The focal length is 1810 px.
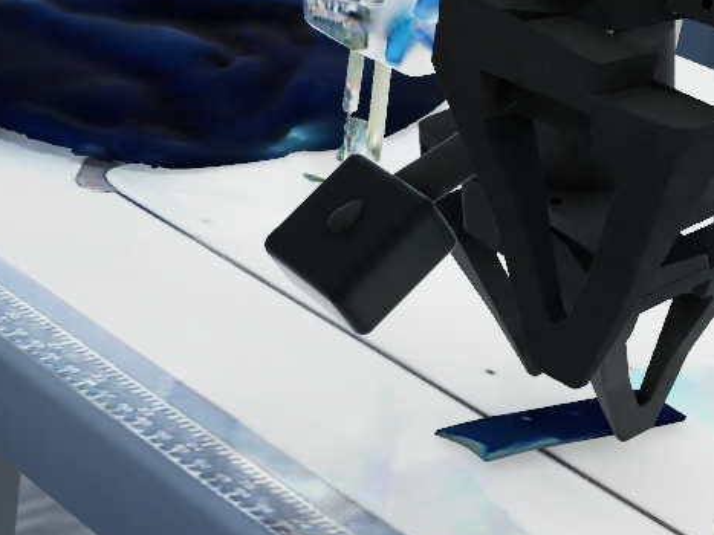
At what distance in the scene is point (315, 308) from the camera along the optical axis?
69.3 cm

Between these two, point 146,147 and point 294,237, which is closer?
point 294,237

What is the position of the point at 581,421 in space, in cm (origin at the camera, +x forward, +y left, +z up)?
(62.9, -7.8, -5.4)

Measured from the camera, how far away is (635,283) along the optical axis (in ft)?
1.22

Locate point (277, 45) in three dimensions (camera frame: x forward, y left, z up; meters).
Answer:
(0.966, 0.042, 0.119)

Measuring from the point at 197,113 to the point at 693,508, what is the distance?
0.35 metres

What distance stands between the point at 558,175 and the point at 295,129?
0.33m

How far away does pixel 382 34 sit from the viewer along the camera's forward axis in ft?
2.41

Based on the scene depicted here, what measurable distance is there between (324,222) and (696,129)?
210 millimetres

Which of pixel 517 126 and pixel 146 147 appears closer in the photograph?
pixel 517 126

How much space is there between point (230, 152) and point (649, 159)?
498 mm

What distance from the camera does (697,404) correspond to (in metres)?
0.67

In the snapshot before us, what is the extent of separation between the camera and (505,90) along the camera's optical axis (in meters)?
0.38

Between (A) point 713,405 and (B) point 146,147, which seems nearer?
(A) point 713,405

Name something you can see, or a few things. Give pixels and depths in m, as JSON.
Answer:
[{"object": "dark navy strip", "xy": [512, 440], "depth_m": 0.608}]

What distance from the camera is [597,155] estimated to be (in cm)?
35.4

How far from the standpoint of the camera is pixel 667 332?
596 millimetres

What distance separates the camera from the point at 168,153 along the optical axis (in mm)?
803
